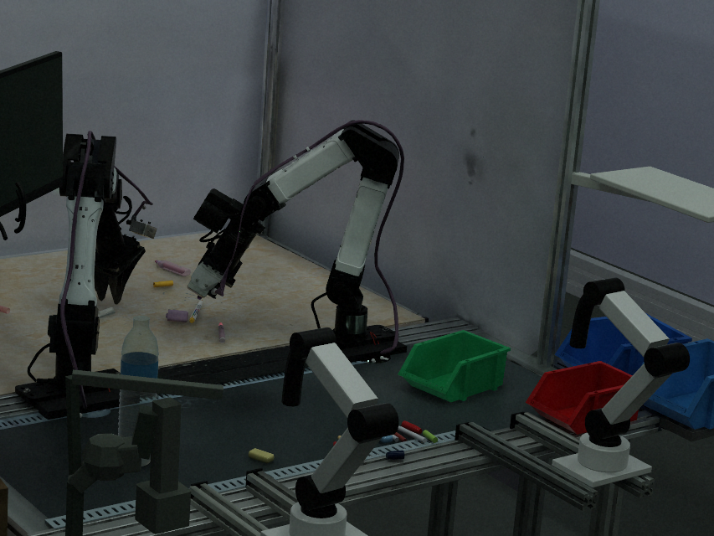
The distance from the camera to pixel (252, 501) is 2.89 m.
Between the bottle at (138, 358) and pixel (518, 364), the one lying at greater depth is pixel (518, 364).
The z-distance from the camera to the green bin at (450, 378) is 3.34 m.
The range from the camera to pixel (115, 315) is 3.66 m.
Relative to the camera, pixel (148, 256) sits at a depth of 4.05 m.
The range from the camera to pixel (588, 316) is 3.02 m.
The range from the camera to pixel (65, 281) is 3.23 m.
